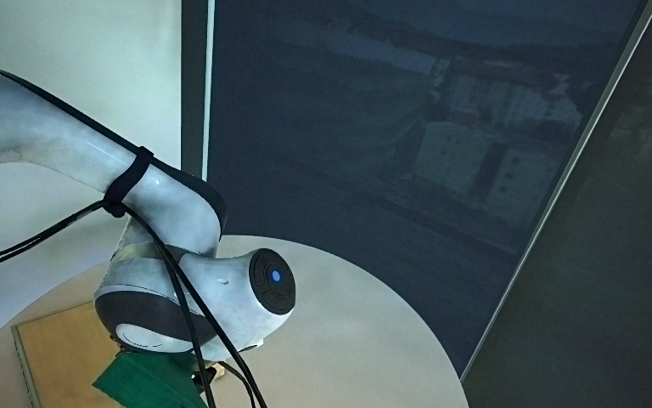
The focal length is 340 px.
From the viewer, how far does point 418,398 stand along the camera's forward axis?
72.5 cm

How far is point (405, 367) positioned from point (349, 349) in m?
0.137

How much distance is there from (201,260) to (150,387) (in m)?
0.170

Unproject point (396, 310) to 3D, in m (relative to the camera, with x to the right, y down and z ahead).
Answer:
(0.205, 0.309, 0.971)

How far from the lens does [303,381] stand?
710mm

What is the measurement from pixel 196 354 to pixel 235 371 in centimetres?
22.9

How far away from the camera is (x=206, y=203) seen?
0.367m

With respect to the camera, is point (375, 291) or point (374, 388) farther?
point (375, 291)

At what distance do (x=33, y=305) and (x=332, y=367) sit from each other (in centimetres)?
68.7

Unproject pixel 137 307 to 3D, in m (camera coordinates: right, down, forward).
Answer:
(-0.156, 0.086, 0.278)

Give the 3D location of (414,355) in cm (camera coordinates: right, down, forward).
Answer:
(22.0, 37.6, 83.1)

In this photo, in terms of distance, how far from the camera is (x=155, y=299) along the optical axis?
0.925 ft

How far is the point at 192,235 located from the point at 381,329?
0.695 meters

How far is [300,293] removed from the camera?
0.959 metres

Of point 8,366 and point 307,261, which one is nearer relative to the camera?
point 8,366

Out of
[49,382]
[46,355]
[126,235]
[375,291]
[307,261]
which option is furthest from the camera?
[307,261]

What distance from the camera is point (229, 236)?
1155 millimetres

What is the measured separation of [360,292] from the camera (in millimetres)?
1013

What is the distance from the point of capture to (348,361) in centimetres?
77.7

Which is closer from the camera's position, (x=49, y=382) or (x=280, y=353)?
(x=49, y=382)

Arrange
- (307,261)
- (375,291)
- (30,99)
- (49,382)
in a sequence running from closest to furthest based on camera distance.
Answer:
(30,99)
(49,382)
(375,291)
(307,261)

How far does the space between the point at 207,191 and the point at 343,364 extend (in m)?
0.575

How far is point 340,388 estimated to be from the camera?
712 millimetres
